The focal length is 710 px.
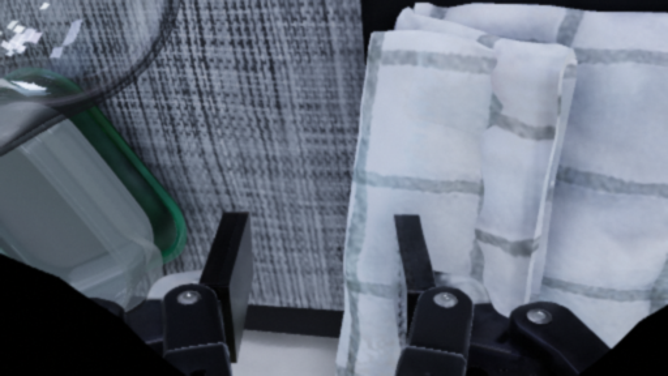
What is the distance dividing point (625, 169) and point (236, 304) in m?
0.114

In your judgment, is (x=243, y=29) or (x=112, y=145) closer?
(x=243, y=29)

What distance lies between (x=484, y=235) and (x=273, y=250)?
3.92 inches

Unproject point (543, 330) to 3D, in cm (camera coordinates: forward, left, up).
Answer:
(14.0, -4.1, -2.8)

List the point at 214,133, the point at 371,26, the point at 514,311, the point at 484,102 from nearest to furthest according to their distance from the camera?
the point at 514,311
the point at 484,102
the point at 371,26
the point at 214,133

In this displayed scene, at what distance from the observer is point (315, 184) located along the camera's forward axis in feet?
0.846

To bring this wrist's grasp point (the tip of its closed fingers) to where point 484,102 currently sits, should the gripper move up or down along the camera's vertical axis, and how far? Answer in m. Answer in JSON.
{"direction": "up", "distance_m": 0.038}

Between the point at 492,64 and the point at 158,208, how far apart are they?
0.145 metres

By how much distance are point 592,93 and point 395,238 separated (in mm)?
72

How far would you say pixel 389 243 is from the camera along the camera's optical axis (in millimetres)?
214

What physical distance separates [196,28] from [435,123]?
9.0 centimetres

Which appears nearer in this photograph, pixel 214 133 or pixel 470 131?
pixel 470 131

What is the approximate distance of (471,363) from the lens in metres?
0.147

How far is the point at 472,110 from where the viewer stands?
19.2 cm

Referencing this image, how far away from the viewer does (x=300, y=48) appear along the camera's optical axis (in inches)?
9.06

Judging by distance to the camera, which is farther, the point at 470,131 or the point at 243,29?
the point at 243,29

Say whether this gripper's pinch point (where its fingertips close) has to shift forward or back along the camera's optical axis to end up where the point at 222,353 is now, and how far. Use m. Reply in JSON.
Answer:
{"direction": "back", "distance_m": 0.070}

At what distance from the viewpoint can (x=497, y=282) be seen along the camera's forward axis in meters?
0.210

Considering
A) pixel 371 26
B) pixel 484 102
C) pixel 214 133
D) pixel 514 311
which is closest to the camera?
pixel 514 311

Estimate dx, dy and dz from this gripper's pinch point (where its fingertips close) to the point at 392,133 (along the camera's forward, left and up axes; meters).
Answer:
(0.005, -0.020, 0.030)

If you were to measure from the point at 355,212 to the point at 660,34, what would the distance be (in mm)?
98

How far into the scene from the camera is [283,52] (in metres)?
0.232

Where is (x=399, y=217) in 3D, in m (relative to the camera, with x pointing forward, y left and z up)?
(0.187, -0.017, -0.008)

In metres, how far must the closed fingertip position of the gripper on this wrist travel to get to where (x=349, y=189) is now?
0.062

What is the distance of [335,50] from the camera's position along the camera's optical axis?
8.97 inches

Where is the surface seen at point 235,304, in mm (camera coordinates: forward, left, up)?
(165, 23, -27)

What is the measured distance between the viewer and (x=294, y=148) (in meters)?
0.251
